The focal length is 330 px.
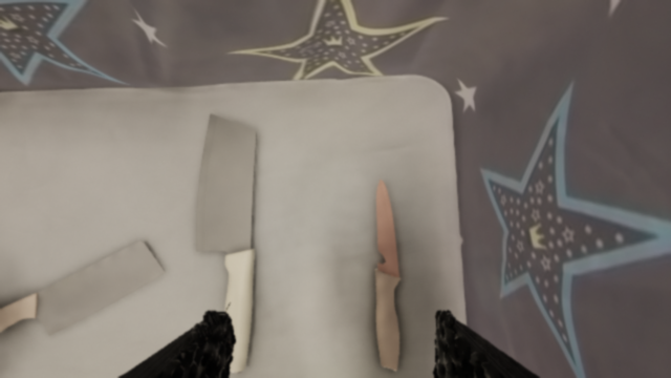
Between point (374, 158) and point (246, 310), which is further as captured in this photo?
point (374, 158)

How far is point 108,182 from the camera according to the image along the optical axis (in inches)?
14.89

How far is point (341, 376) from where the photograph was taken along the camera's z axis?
358mm

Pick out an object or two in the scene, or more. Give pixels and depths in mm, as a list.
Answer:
- white handled cleaver knife (224, 201): 368 mm
- grey bladed knife (136, 264): 365 mm
- pink bladed paring knife (386, 305): 352 mm

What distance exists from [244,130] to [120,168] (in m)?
0.152

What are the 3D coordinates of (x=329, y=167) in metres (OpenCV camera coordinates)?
(-0.007, -0.025, 0.378)

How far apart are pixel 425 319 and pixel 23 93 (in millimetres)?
536

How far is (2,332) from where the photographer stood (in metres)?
0.365

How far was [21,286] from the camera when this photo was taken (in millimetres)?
369

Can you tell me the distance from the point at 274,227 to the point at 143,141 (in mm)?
184

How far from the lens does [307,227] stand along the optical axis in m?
0.372

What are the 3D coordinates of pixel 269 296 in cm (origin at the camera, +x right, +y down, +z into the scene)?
(-7.3, 12.0, 36.6)

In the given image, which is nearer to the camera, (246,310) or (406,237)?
(246,310)

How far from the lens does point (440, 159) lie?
1.238ft

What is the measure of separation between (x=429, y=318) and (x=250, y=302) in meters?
0.197

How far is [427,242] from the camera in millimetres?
369

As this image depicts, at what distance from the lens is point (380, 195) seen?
371mm
